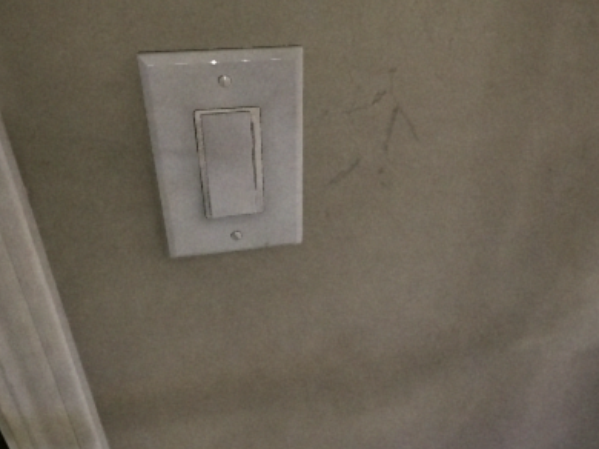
1. From the camera, how far is the light switch rocker at 218,157?
A: 31.7 cm B: 59.1 cm
A
2. Tell which is farther away: point 131,354 or point 443,156.
A: point 443,156 B: point 131,354
B
3. Depth estimate for point 320,294, please.
A: 23.6 cm B: 14.0 cm C: 39.9 cm
C
4. Tell me the distance from the viewpoint to point 397,86.
A: 31.8 cm B: 15.7 cm
A
5. Which is farther out, point 14,16 or point 36,362?
A: point 14,16 B: point 36,362
B
6. Estimate the camera's range to point 148,236.
A: 34.9 cm B: 24.7 cm C: 49.4 cm
A
7. What is the distance between point 320,294 and the light switch rocker at 218,157, measured point to point?
A: 12.9 cm B: 24.6 cm
A
8. Kindly provide the distance between point 148,236 and point 36,362.
A: 11.0 cm B: 5.2 cm C: 23.1 cm
A
